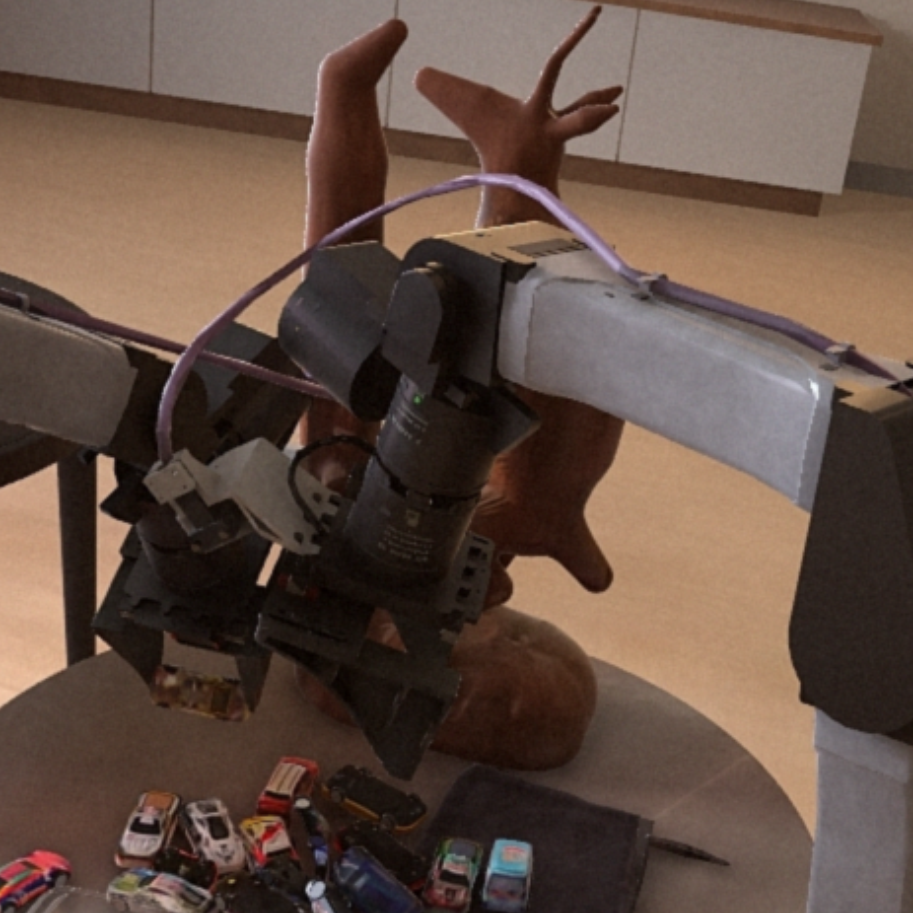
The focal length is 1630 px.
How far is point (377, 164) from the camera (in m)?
1.04
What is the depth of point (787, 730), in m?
2.01
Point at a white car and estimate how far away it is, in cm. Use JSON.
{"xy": [204, 821], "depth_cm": 103.2}
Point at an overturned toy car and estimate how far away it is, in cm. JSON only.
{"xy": [391, 811], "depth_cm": 107.4}
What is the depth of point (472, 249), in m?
0.70
